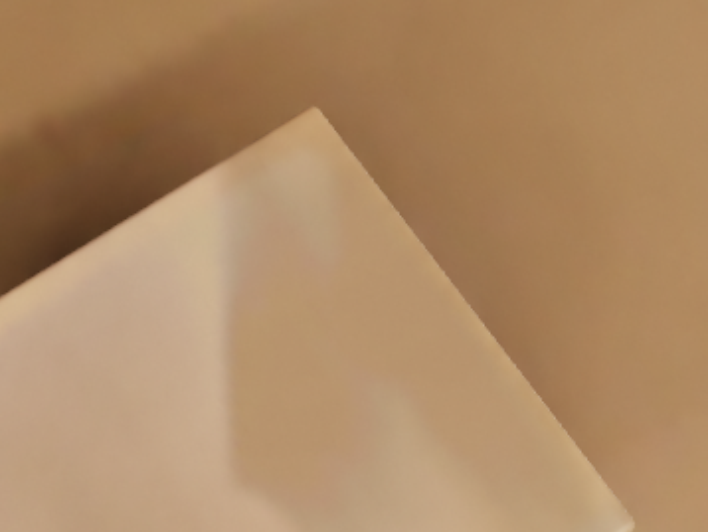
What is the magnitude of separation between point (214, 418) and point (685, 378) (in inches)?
3.53

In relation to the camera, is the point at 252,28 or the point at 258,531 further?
the point at 252,28

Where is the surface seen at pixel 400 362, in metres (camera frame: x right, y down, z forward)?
(0.005, 0.010, 0.148)

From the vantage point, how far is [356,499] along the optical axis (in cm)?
14.3

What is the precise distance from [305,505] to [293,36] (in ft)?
0.35

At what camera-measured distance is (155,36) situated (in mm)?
230

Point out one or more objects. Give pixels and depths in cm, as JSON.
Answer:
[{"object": "small block", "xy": [236, 424], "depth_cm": 14.6}]

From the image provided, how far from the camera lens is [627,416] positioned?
207 millimetres

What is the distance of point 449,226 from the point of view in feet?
0.71

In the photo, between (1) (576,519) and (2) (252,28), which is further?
(2) (252,28)

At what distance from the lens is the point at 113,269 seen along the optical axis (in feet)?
0.50

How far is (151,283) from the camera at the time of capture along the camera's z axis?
0.497 feet

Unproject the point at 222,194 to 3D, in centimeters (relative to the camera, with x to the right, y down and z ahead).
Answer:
(-1.4, -0.8, 15.5)

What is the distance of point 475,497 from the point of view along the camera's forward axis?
0.14m

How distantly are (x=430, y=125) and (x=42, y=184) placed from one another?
6.1 centimetres

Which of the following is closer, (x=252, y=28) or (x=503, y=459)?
(x=503, y=459)

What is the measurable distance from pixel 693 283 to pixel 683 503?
0.112 feet

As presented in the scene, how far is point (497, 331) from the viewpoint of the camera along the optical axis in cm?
21.2
